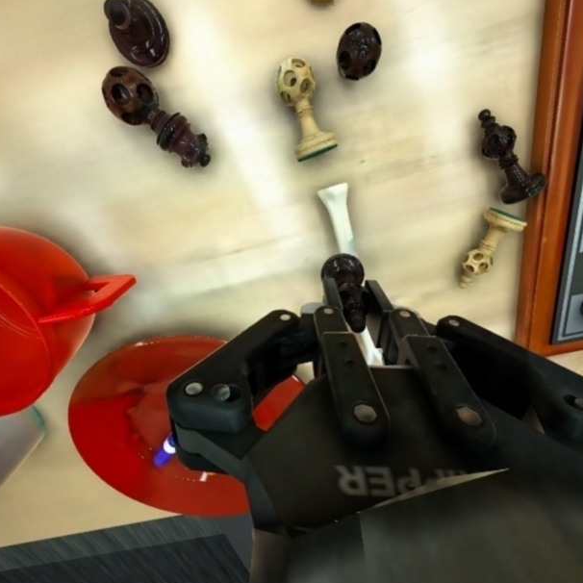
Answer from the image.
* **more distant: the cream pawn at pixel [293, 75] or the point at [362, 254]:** the point at [362, 254]
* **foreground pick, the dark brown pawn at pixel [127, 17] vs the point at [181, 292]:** the dark brown pawn at pixel [127, 17]
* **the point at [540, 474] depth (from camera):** 6.4 cm
